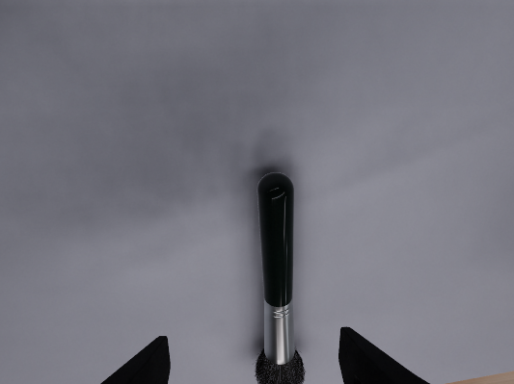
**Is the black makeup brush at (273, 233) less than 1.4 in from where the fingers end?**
No

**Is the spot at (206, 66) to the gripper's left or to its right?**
It's left for the spot at (206, 66).

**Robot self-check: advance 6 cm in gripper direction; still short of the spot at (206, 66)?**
No

